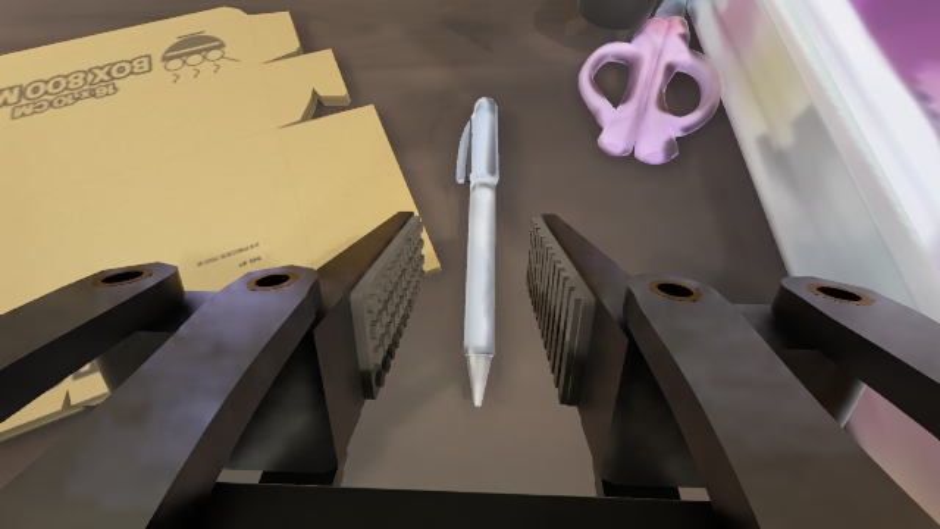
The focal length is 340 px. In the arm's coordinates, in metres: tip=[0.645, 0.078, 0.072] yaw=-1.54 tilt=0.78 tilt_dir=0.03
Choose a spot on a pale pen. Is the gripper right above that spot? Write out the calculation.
Pale pen: at (482, 304)
Where the gripper would land: (475, 287)
Offset right in the picture: about 0.003 m
Offset up in the picture: about -0.007 m
Picture right, in the arm's axes = (cos(yaw), sin(yaw)) = (cos(-1.54), sin(-1.54)) = (0.031, -1.000)
Picture up, in the arm's axes = (-sin(yaw), cos(yaw)) = (1.000, 0.031)
Move = offset right * picture right + offset up * picture up = 0.003 * (0.031, -1.000) + (-0.007) * (1.000, 0.031) = (-0.007, -0.003) m
New position = tip + move = (0.645, 0.078) + (-0.007, -0.003) = (0.638, 0.075) m
Distance to move = sqrt((-0.007)^2 + (-0.003)^2) = 0.008 m
Lined up (within 0.02 m)? 0.008 < 0.02, so yes
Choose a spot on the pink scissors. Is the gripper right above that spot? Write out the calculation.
Pink scissors: at (652, 71)
Where the gripper would land: (475, 287)
Offset right in the picture: about 0.095 m
Offset up in the picture: about 0.129 m
Picture right, in the arm's axes = (cos(yaw), sin(yaw)) = (cos(-1.54), sin(-1.54)) = (0.031, -1.000)
Picture up, in the arm's axes = (-sin(yaw), cos(yaw)) = (1.000, 0.031)
Move = offset right * picture right + offset up * picture up = 0.095 * (0.031, -1.000) + 0.129 * (1.000, 0.031) = (0.132, -0.091) m
New position = tip + move = (0.645, 0.078) + (0.132, -0.091) = (0.777, -0.013) m
Distance to move = sqrt(0.132^2 + (-0.091)^2) = 0.160 m
Lined up (within 0.02 m)? 0.160 >= 0.02, so no
